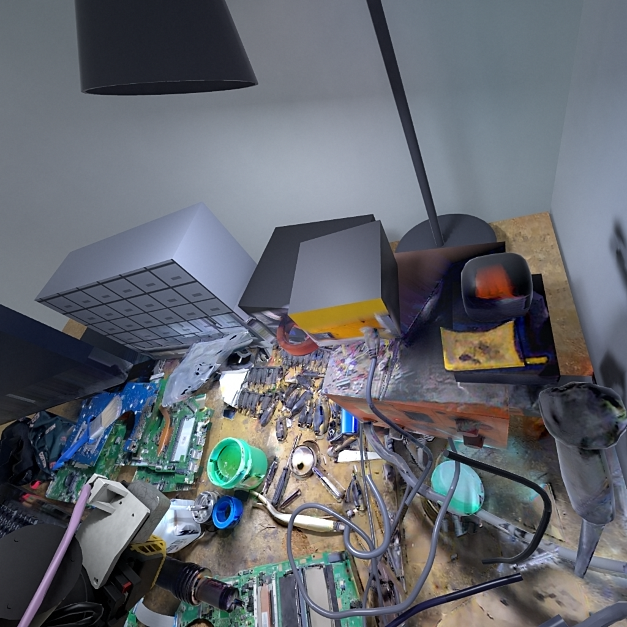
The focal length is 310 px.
Is the surface at (481, 225) at a shallower depth than the plastic bag at pixel (191, 373)?
Yes
How much more depth does the surface at (270, 324) have than the small parts cabinet at pixel (164, 286)? Tell me briefly.
The surface at (270, 324) is 7.9 cm farther back.
How much larger is the depth of the surface at (17, 354) than that of the surface at (155, 19)? Tell me briefly.
About 35.6 cm.
What's the distance from my viewpoint to the blue tape roll at pixel (217, 514)? Tell me briefly.
Estimated at 44.8 cm.
